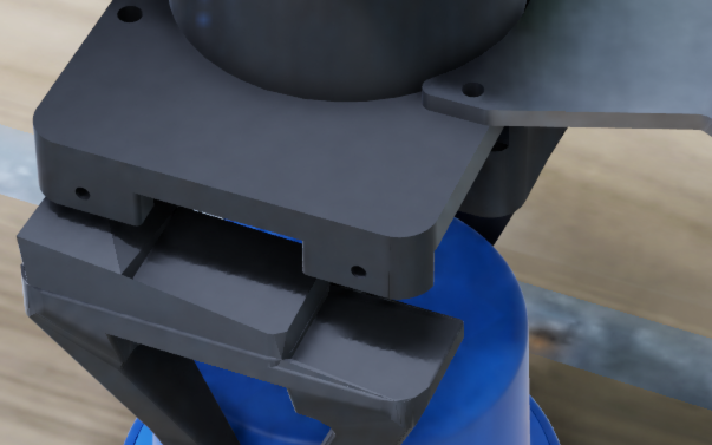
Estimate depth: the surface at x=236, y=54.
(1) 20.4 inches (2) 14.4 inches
1
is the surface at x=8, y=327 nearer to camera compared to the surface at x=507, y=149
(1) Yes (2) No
2
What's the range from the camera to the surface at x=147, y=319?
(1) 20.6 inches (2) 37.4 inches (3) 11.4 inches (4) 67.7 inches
1
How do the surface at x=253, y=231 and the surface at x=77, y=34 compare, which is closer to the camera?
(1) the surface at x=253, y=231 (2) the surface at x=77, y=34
1
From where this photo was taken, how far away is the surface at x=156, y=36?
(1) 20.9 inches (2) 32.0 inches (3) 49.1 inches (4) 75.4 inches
1
